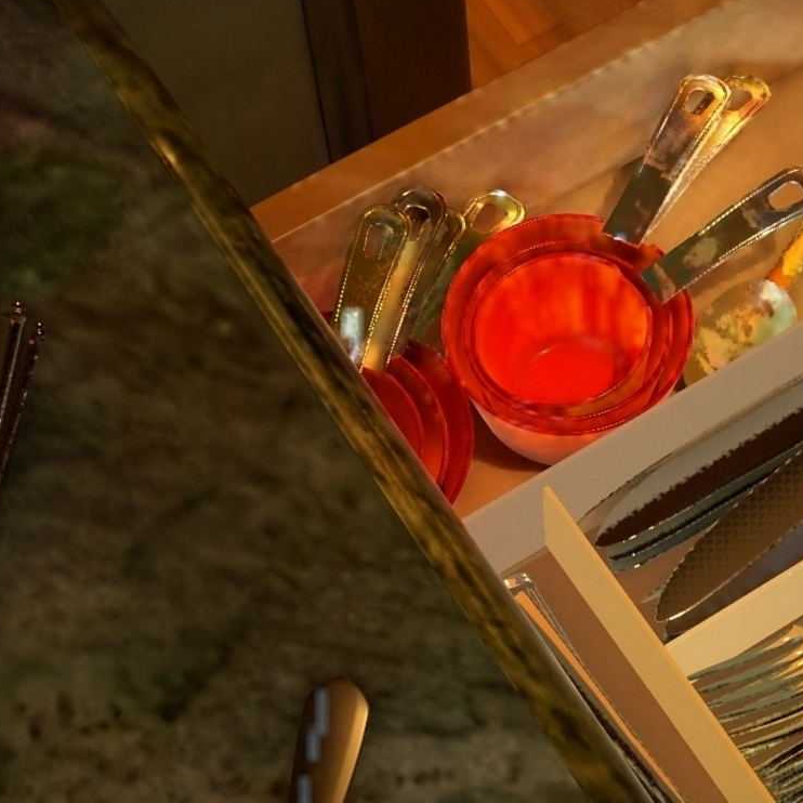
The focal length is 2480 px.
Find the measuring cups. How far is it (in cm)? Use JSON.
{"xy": [358, 308], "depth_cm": 83.7}
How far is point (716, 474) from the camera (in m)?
0.85
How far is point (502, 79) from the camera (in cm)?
87.1
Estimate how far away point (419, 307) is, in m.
0.85
